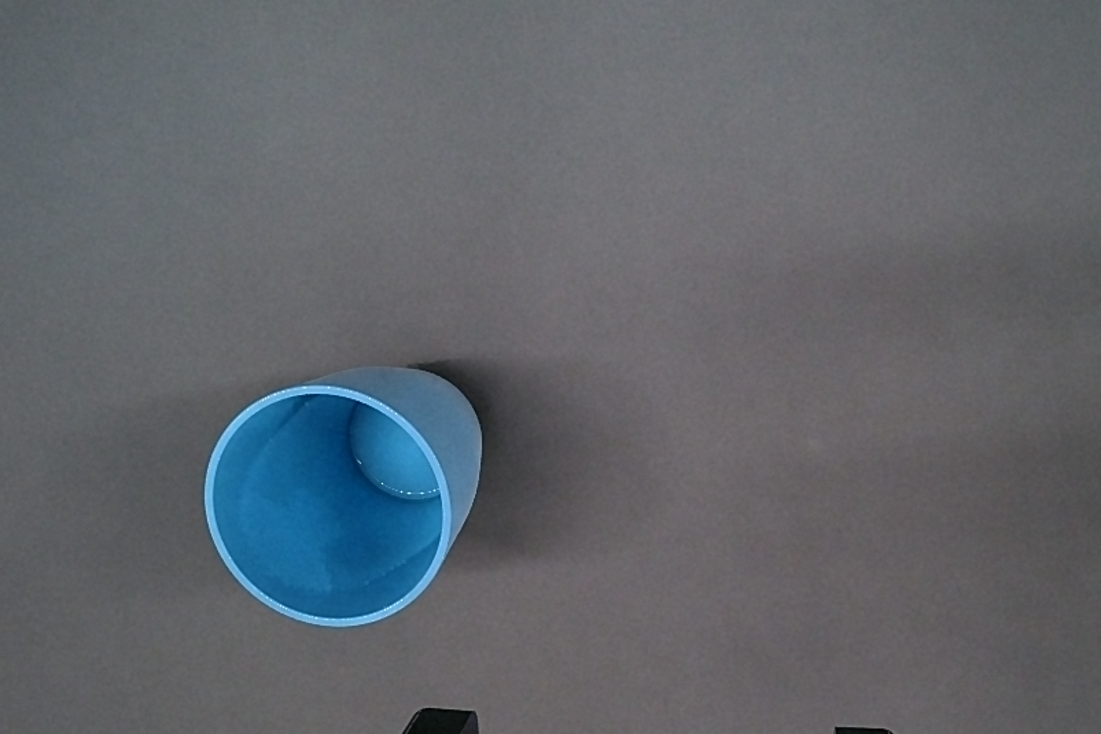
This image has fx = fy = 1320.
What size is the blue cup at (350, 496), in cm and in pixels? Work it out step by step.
Physical size ≈ 8.5 cm
Endpoints: (204, 496), (474, 496)
Apparent size = 474 - 204 = 270 px
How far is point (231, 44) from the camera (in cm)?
48.7
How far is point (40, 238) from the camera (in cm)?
50.7
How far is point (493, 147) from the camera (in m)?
0.489
